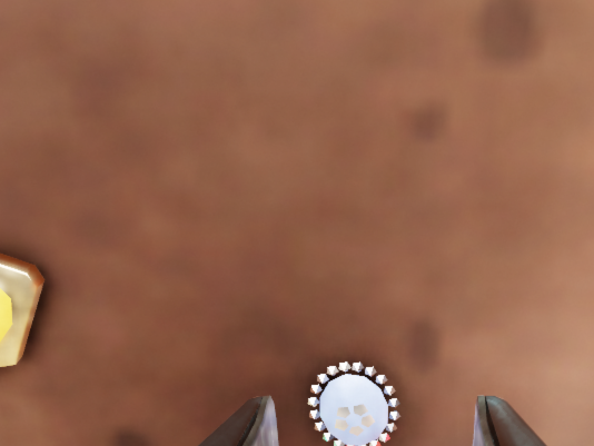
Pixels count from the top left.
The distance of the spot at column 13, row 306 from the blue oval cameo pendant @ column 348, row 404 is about 6 cm.
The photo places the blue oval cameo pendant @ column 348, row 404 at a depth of 11 cm.
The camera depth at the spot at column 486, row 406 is 8 cm.
